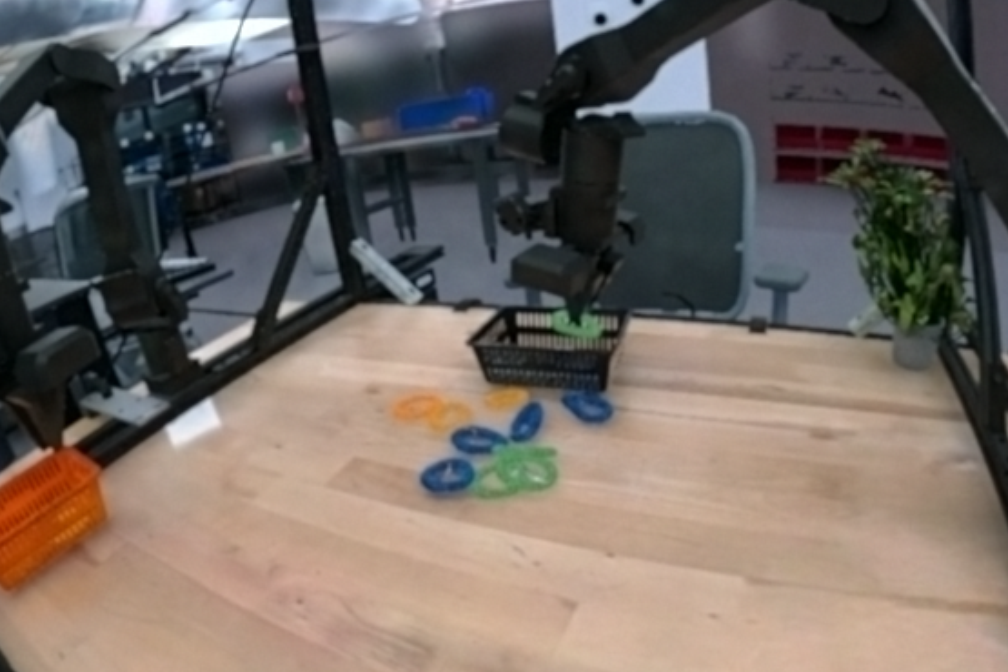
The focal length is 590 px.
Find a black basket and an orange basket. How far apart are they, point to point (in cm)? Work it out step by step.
Black basket: pixel (529, 369), depth ~ 58.4 cm
Orange basket: pixel (29, 554), depth ~ 38.2 cm
Gap across the image ~ 47.1 cm
Depth gap = 58.4 - 38.2 = 20.2 cm
Total distance = sqrt(gap across the image**2 + depth gap**2) = sqrt(47.1**2 + 20.2**2) = 51.2 cm
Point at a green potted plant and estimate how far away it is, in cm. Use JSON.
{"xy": [912, 306], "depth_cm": 47.8}
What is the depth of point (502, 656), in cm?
31.3
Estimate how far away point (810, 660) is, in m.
0.271
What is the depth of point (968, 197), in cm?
44.0
